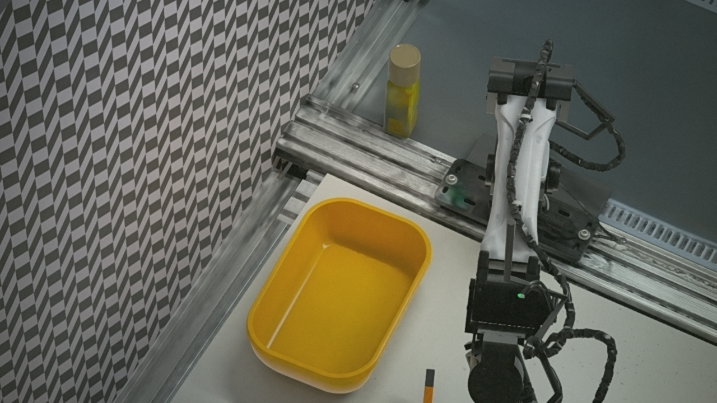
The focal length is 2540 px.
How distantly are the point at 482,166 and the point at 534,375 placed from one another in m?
0.303

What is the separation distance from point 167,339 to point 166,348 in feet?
0.040

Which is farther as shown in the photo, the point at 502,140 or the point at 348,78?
the point at 348,78

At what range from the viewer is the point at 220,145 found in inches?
118.83

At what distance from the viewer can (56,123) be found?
251.3 centimetres

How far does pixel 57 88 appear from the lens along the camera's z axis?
247.8cm

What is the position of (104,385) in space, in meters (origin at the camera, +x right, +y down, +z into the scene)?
(-0.299, 0.217, 2.989)

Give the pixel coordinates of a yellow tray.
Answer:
(317,296)

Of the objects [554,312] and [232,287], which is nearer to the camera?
[554,312]

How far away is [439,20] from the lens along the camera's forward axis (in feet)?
10.932

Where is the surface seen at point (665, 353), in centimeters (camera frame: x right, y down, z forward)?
(36.7, 18.2, 303.5)

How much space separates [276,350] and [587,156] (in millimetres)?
488

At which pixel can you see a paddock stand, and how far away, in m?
[430,371], 2.952 m

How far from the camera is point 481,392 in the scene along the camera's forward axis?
2.592 m

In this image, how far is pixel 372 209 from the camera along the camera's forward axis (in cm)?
306.9

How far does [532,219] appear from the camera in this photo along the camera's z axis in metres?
2.668

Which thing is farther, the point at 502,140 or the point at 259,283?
the point at 259,283

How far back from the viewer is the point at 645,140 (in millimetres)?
3225

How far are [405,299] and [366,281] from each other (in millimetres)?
103
